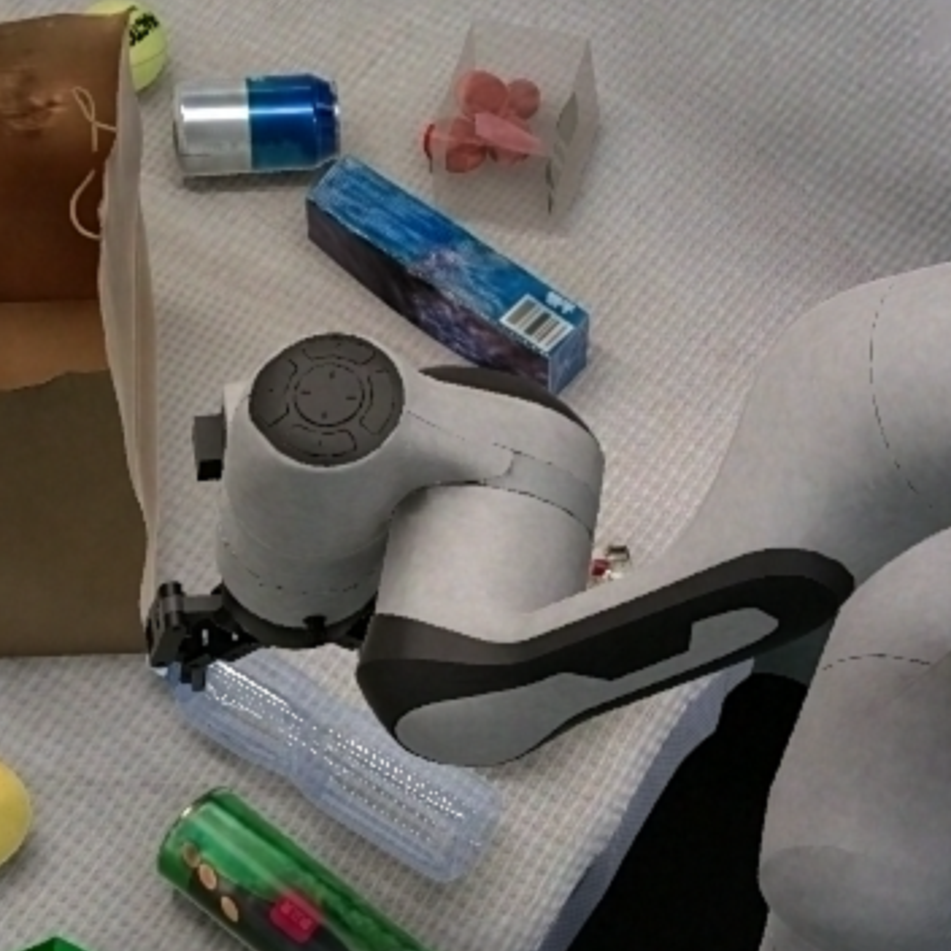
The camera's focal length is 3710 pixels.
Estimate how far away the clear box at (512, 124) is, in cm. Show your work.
True span ~ 13.2 cm
Opposite edges: (495, 223), (529, 27)
Span in the image = sqrt((529 - 495)**2 + (223 - 27)**2) = 199 px
Distance = focal length * true span / span in the image = 3710 * 13.2 / 199 = 246.1 cm
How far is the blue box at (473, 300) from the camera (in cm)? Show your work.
True span ~ 21.5 cm
Opposite edges: (311, 190), (579, 372)
Span in the image = sqrt((579 - 311)**2 + (372 - 190)**2) = 324 px
Distance = focal length * true span / span in the image = 3710 * 21.5 / 324 = 246.2 cm
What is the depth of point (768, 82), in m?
2.543
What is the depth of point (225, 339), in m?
2.413
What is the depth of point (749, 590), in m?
1.590
